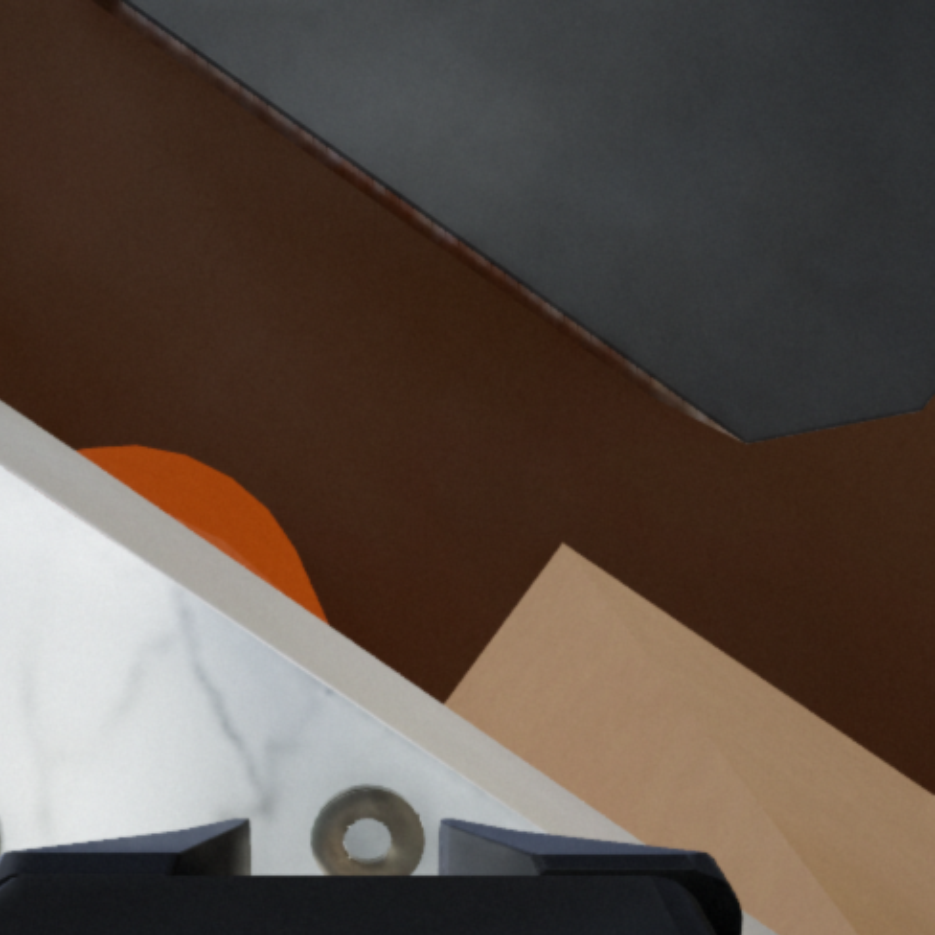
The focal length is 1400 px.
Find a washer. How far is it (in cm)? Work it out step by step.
Position in the image: (403, 826)
Edge pixels: (312, 829), (423, 829)
Apparent span = 423 − 312 = 111 px
Actual span ≈ 1.7 cm
Depth = focal length × actual span ÷ apparent span = 1400 × 1.7 ÷ 111 = 21.4 cm
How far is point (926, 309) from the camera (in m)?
0.679
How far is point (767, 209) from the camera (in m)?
0.667
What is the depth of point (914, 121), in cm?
65.6
